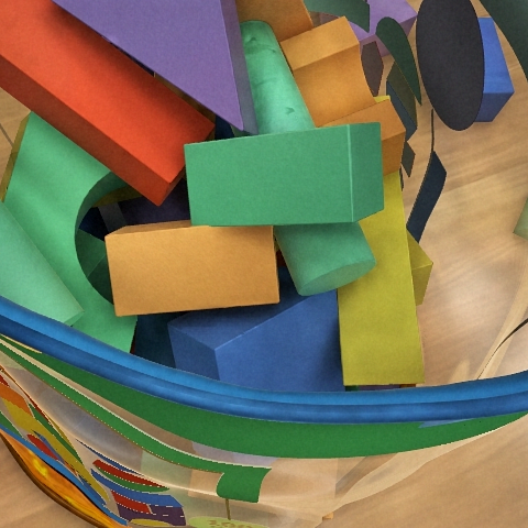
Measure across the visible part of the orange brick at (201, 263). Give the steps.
True size ≈ 7.4 cm
Opposite edges: (109, 271), (275, 258)
Apparent size = sqrt((275 - 109)^2 + (271 - 258)^2) = 167 px
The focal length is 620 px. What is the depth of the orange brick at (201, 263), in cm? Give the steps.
Depth = focal length * true size / apparent size = 620 * 7.4 / 167 = 27.5 cm
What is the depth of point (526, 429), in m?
0.41
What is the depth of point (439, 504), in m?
0.39
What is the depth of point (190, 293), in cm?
27.4
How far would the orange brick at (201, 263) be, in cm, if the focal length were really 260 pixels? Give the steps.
Depth = focal length * true size / apparent size = 260 * 7.4 / 167 = 11.5 cm
